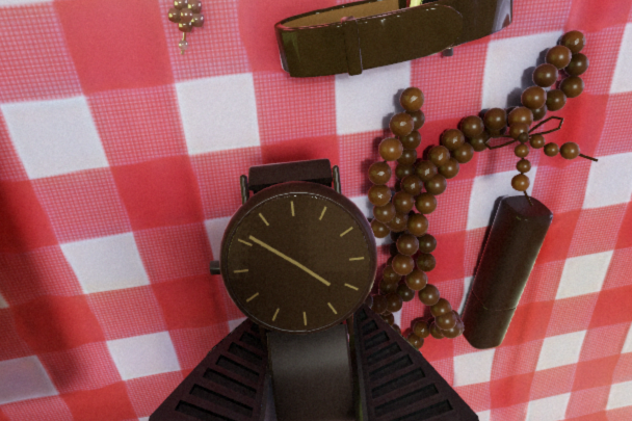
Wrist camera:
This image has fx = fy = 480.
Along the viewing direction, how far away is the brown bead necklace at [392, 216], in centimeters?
16.5 cm
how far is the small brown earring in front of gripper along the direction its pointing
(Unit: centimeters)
4.0 cm
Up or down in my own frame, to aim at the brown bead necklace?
up
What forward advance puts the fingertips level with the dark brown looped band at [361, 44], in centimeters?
2.7 cm
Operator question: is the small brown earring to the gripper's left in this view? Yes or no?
yes
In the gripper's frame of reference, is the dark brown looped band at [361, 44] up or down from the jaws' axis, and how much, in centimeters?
up: 8.1 cm
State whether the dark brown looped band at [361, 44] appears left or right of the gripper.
right
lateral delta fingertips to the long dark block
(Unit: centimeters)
right: 7.3 cm
